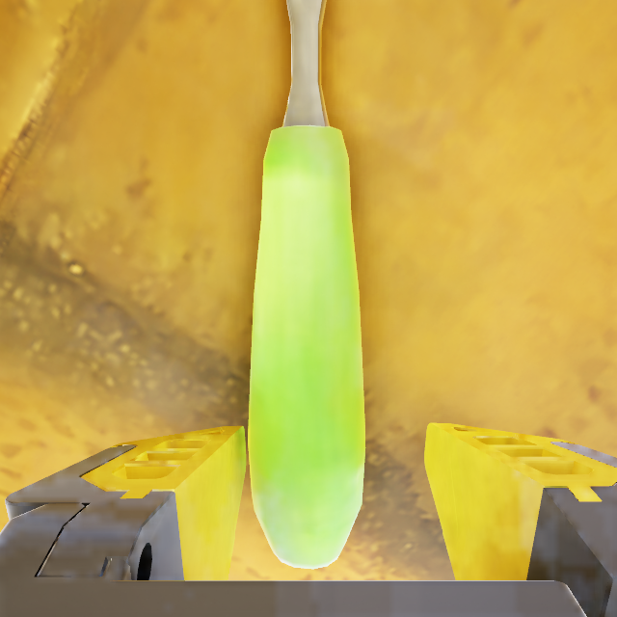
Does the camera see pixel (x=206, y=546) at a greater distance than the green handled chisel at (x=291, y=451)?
nope

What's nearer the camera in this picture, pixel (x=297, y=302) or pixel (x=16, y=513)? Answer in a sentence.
Pixel (x=16, y=513) is the nearer one.

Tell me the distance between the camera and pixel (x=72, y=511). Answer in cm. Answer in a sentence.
The camera is 6.4 cm from pixel (x=72, y=511).

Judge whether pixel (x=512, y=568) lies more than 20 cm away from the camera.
nope

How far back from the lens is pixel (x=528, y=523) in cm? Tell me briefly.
About 7.8 cm from the camera.

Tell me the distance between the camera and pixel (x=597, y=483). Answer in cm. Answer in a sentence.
It's 7.4 cm away.

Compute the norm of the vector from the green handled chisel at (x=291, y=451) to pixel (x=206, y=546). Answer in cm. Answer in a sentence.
It comes to 3.2 cm.

